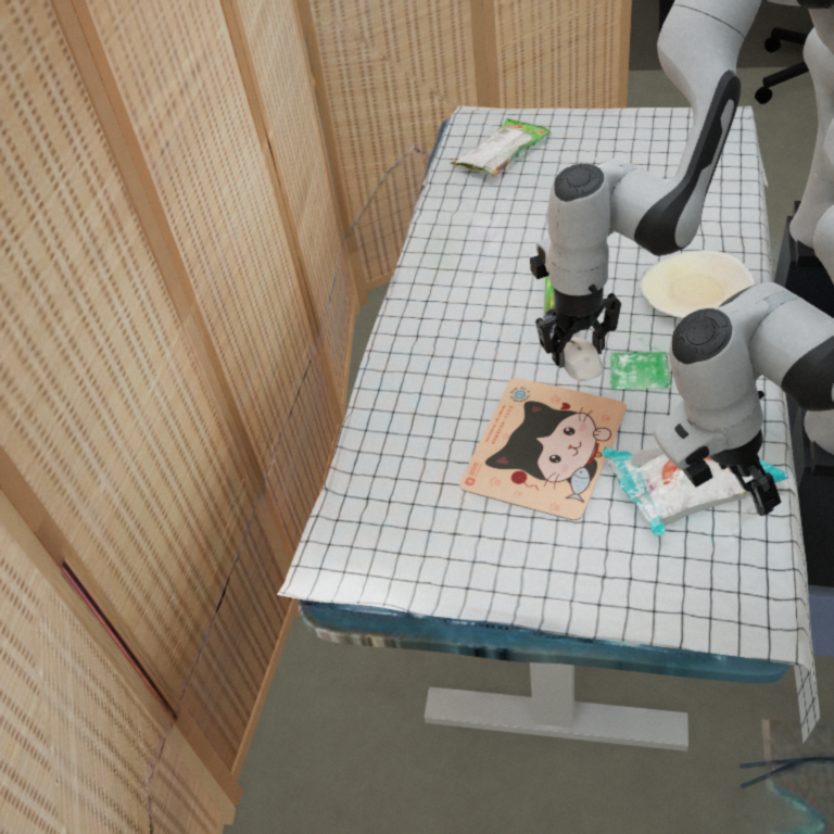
<question>Can you estimate how wide the green sachet actually is? Roughly is fine. Don't use digits.</question>
<answer>Ten centimetres</answer>
<question>hey which is further back, the white mouse at x=580, y=366 or the snack bag at x=521, y=136</question>
<answer>The snack bag</answer>
<question>Guess how far the green sachet is from the lens. Roughly is fine. Don't use digits.</question>
<answer>One hundred sixty-eight centimetres</answer>
<question>Straight-line distance, the green sachet at x=647, y=365 to the white mouse at x=580, y=366? Roughly is fine. Don't use digits.</question>
<answer>Nineteen centimetres</answer>
